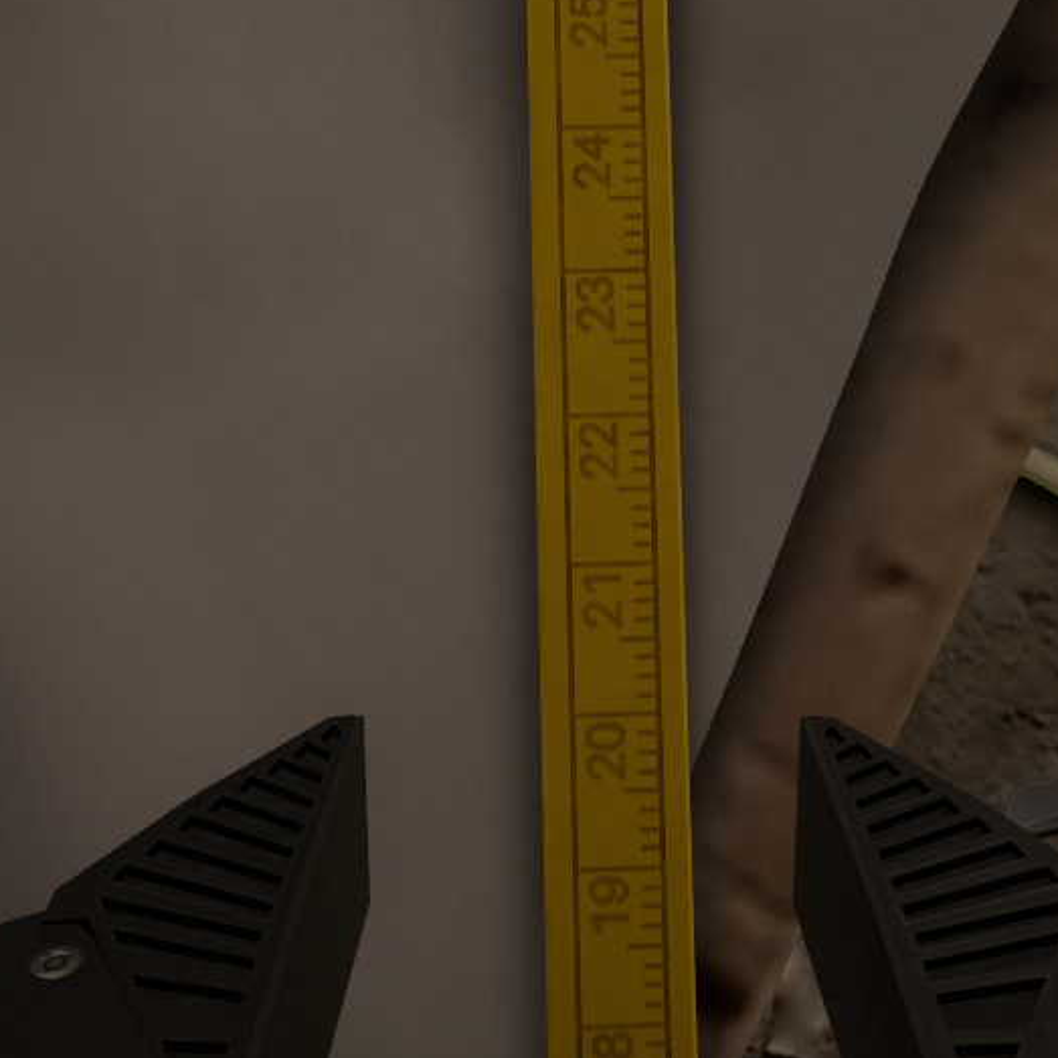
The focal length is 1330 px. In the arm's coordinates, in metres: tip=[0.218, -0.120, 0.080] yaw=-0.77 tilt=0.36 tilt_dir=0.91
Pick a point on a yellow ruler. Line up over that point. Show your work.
Yellow ruler: pixel (618, 140)
Spot straight below the gripper: (590, 739)
Gap right in the image ≈ 0.005 m
Gap up in the image ≈ 0.104 m
Image right, in the arm's axes = (cos(yaw), sin(yaw)) = (cos(-0.77), sin(-0.77)) = (0.718, -0.696)
Image up, in the arm's axes = (-sin(yaw), cos(yaw)) = (0.696, 0.718)
Move = gap right * image right + gap up * image up = 0.005 * (0.718, -0.696) + 0.104 * (0.696, 0.718) = (0.076, 0.071) m
Target = tip + move = (0.218, -0.120) + (0.076, 0.071) = (0.294, -0.049) m
Distance to move = sqrt(0.076^2 + 0.071^2) = 0.104 m
Lined up to begin with (within 0.02 m)? 0.104 >= 0.02, so no
